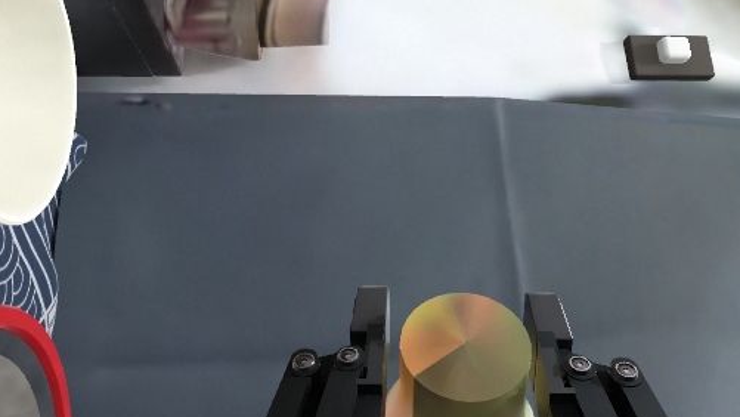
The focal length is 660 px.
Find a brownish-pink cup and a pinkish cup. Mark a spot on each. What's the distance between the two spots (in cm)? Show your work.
Brownish-pink cup: at (213, 27), depth ≈ 45.2 cm
Pinkish cup: at (281, 0), depth ≈ 46.1 cm
Offset in the image plane ≈ 4.9 cm
Depth offset = 46.1 − 45.2 = 0.9 cm
Straight-line distance = √(offset in the image plane² + depth offset²) = √(4.9² + 0.9²) = 5.0 cm
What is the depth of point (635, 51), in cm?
54.8
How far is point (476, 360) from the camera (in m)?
0.15
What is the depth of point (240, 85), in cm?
51.1
